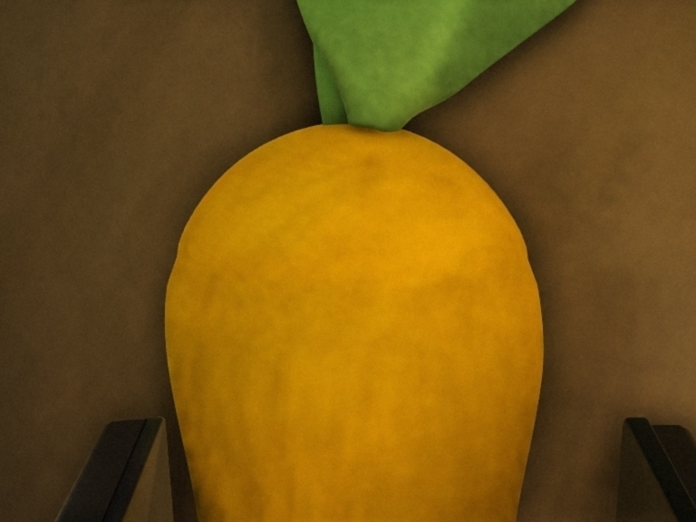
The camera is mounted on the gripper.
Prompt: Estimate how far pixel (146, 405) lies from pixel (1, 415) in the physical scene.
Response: 21 mm.

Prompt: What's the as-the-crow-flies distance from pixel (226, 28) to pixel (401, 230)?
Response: 50 mm.

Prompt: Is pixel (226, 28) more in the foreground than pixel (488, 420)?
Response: No.

